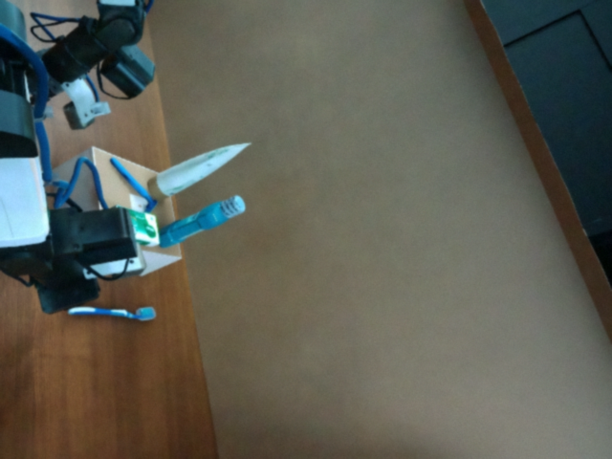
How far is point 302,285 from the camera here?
941 millimetres

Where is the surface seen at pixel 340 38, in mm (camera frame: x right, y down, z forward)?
(77, -419, 1024)

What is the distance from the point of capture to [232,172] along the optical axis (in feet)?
3.533

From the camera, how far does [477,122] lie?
2.794ft

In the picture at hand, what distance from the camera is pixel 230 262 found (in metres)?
1.028

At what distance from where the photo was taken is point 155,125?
1.172 metres

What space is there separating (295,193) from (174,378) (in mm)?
444

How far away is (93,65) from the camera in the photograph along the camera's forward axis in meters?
0.747

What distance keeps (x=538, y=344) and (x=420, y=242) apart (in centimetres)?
25.3

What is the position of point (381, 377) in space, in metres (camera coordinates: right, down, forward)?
(0.135, 0.266, 0.839)

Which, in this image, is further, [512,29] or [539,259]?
[512,29]

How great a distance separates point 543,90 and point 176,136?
1.501m

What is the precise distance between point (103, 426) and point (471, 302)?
63.6cm

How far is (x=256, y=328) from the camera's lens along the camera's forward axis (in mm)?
968

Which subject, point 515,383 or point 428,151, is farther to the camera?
point 428,151

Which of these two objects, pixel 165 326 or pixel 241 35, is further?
pixel 241 35

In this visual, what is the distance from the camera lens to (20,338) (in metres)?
0.673
